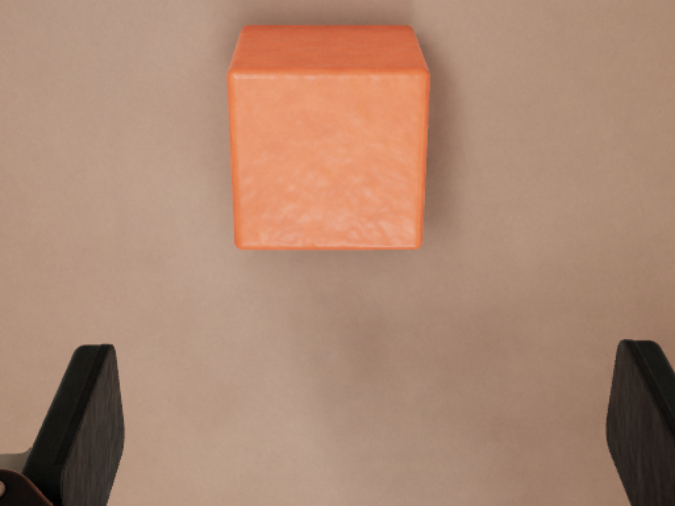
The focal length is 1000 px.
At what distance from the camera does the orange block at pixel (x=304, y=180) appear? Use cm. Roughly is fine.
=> 26
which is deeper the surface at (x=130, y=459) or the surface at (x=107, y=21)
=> surface at (x=130, y=459)
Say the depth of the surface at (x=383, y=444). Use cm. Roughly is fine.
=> 36
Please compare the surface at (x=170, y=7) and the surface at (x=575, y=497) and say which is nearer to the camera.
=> surface at (x=170, y=7)
